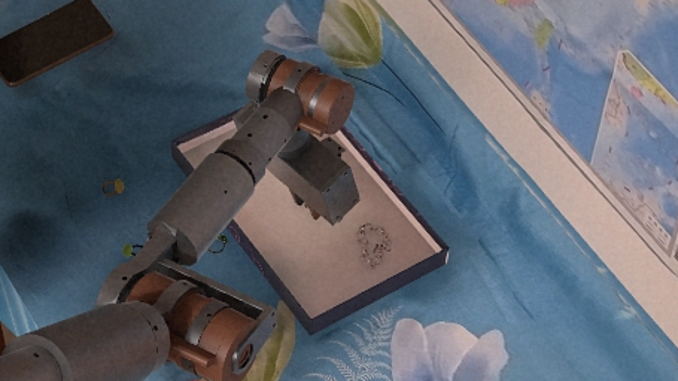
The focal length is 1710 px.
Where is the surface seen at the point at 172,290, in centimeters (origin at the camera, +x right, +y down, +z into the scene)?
(-14.8, 8.9, 150.7)

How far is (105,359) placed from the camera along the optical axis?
4.490 feet

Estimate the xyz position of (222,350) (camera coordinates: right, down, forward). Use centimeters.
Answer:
(-10.1, 13.9, 147.6)

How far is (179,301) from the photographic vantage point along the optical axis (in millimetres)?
1503

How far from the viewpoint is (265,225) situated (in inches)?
78.26

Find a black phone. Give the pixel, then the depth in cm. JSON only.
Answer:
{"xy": [51, 33], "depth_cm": 215.0}

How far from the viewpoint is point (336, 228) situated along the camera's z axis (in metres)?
1.989

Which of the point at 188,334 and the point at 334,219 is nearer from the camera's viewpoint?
the point at 188,334

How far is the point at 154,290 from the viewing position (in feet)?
4.961

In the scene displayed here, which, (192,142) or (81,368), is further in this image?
(192,142)

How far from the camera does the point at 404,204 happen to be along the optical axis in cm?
199.1

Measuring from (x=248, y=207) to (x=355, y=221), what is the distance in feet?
0.417

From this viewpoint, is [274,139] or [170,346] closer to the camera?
[170,346]

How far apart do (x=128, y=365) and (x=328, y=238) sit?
608mm

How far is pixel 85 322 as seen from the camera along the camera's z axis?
1.385 metres

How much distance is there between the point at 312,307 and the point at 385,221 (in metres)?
0.150

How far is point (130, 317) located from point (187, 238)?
0.166m

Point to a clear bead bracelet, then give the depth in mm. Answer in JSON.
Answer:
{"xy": [364, 241], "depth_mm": 1959}

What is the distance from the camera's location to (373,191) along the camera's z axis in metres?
2.025
